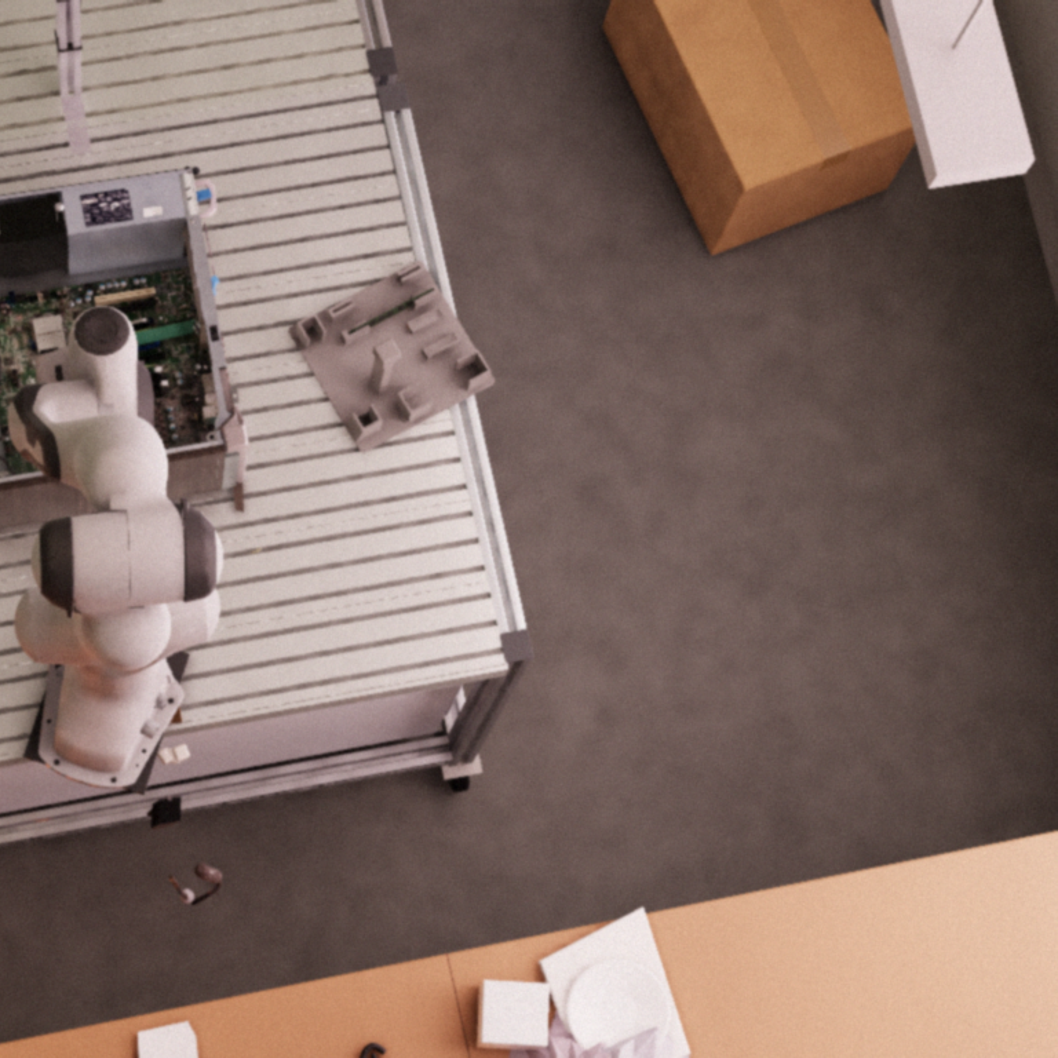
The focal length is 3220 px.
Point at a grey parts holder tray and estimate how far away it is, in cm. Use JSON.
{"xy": [401, 387], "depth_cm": 452.1}
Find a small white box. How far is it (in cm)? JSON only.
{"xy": [526, 1021], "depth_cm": 432.5}
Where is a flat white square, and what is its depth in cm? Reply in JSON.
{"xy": [621, 1007], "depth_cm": 437.4}
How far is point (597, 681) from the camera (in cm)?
527.5
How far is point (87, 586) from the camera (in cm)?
367.9
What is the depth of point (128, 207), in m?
4.39
